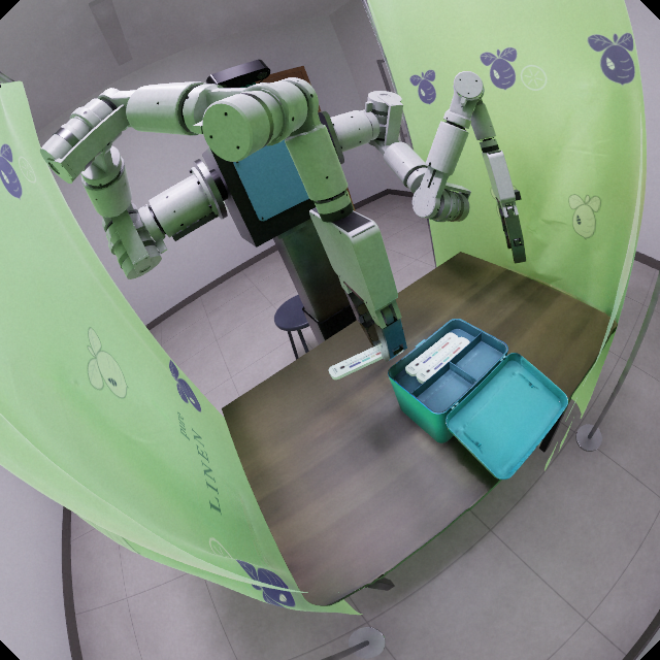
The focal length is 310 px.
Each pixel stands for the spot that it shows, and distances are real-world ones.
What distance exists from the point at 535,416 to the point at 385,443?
0.319m

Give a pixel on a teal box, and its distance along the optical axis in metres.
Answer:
(484, 422), 0.497 metres

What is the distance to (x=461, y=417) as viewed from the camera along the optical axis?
51.3 cm

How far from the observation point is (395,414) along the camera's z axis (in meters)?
0.687

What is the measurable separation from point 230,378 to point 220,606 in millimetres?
1535

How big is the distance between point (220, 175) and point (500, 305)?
84.2 cm

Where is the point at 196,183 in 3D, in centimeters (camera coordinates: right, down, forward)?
(-32.0, -35.2, 64.3)

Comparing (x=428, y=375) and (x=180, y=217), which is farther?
(x=180, y=217)

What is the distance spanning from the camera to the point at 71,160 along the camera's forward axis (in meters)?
0.280

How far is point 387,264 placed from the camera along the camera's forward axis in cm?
39.0

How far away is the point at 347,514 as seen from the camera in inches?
21.26

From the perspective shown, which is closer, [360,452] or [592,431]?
[360,452]

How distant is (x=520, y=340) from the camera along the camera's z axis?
707 millimetres

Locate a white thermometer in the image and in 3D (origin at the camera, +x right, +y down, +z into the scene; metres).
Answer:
[435,367], at (0.211, 0.075, 0.596)

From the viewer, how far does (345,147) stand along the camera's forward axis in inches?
31.16

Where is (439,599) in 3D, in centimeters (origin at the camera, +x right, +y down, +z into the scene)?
(40.6, 99.8, 79.8)

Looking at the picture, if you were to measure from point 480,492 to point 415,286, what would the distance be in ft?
2.339

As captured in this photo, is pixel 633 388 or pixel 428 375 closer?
pixel 428 375

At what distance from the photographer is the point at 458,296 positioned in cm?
91.8
